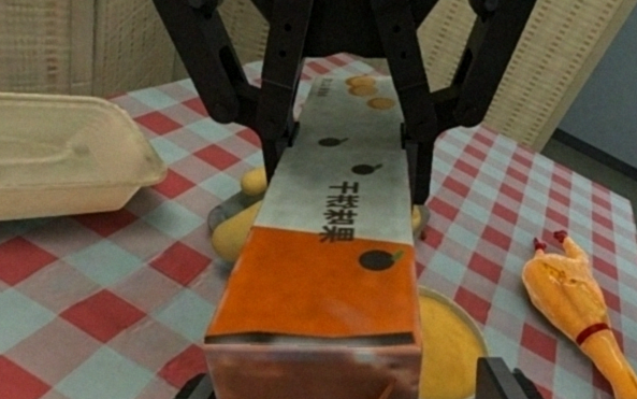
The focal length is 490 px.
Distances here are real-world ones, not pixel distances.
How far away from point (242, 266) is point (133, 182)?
1.012 ft

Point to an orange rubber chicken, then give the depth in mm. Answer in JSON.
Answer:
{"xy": [585, 304], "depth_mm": 470}

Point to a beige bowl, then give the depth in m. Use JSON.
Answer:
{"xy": [468, 319], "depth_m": 0.393}

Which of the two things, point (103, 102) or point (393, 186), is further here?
point (103, 102)

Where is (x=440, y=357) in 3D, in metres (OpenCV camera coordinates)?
(0.093, 0.120, 0.356)

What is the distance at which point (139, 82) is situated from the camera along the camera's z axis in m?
0.977

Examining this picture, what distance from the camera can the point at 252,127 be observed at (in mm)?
209

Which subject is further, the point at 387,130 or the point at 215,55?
the point at 387,130

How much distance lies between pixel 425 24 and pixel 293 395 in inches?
50.51

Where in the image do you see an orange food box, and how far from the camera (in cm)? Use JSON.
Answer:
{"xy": [337, 326], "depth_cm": 11.2}

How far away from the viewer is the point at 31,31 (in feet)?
2.115

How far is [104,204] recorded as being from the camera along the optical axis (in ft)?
1.459

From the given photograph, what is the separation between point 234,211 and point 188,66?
1.003ft

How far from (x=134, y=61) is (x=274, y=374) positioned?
2.975 ft

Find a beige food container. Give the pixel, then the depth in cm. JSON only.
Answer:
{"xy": [58, 144], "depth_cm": 51.7}

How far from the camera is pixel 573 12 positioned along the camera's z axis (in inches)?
45.69

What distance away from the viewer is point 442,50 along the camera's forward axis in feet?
4.222

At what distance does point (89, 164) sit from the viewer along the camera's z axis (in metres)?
0.506

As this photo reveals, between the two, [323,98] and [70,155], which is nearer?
[323,98]

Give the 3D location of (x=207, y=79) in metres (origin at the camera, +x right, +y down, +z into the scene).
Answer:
(-0.040, -0.044, 0.196)

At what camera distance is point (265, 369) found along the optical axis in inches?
4.39
